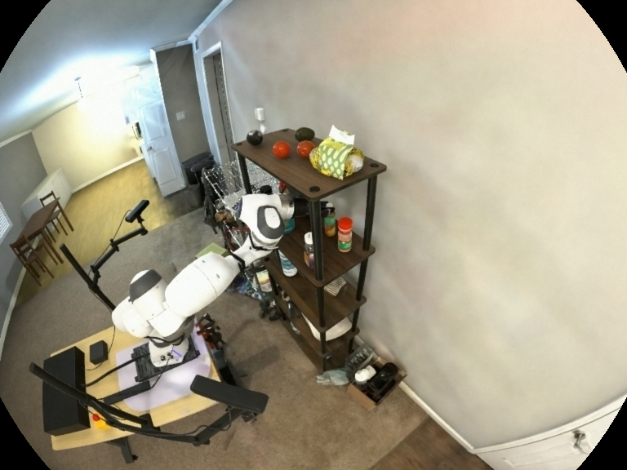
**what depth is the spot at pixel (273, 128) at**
around 1444 millimeters

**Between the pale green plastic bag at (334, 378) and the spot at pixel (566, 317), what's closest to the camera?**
the spot at pixel (566, 317)

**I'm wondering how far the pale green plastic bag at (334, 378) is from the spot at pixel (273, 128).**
around 1689 millimeters

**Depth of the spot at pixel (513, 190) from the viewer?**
around 483 millimeters

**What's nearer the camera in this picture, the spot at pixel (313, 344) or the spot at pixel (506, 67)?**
the spot at pixel (506, 67)

